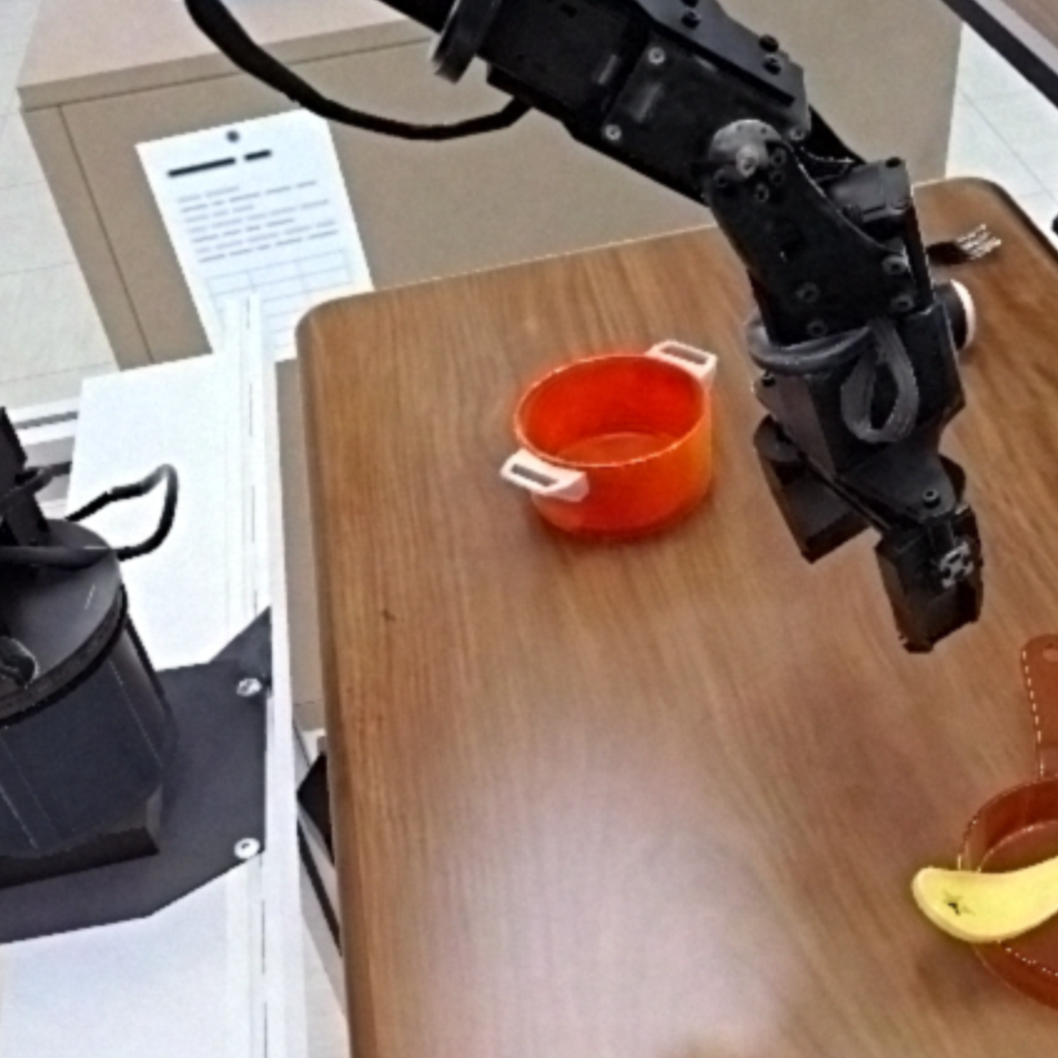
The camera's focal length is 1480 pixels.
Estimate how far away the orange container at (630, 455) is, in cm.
64.1
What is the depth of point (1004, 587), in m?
0.594
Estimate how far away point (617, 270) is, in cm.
81.0
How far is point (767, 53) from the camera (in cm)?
36.9
